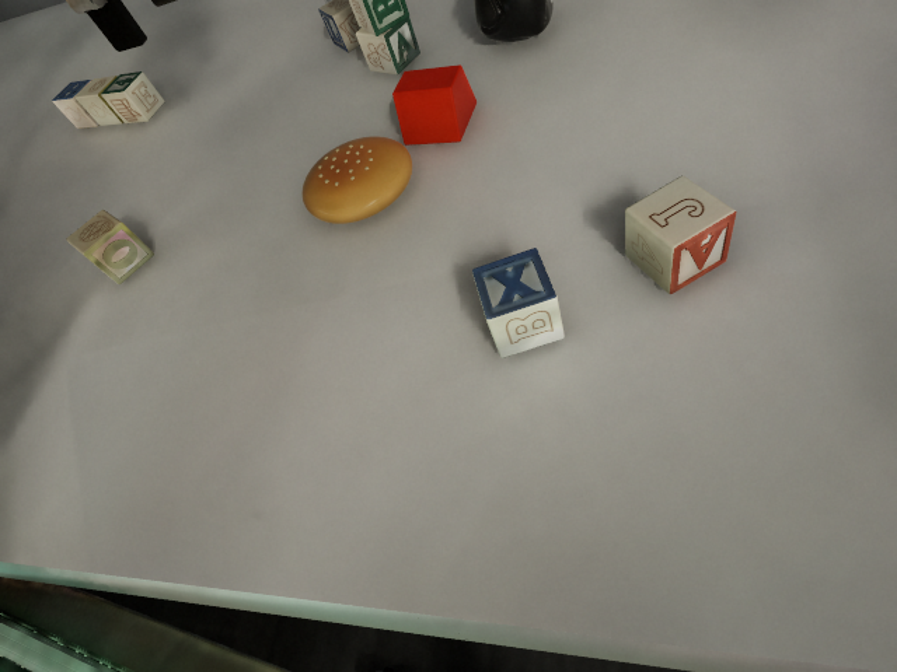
**is the red block located at (x=423, y=94) over 2 cm wide**
Yep.

**Before the grasp: does the wooden alphabet cube located at (x=133, y=94) fit within a 2 cm grip aperture?**
Nope.

**Estimate the alphabet block located at (x=679, y=240)'s real width, not how big it looks in the image. Measure in cm.**
4.4 cm.

**How far does the alphabet block located at (x=679, y=240) lie from the point of view of this shot? Measure in cm.**
21.0 cm.

**Is the cube located at (x=105, y=231) nearer the camera than the wooden alphabet cube located at (x=133, y=94), or is it the reverse?**
The cube.

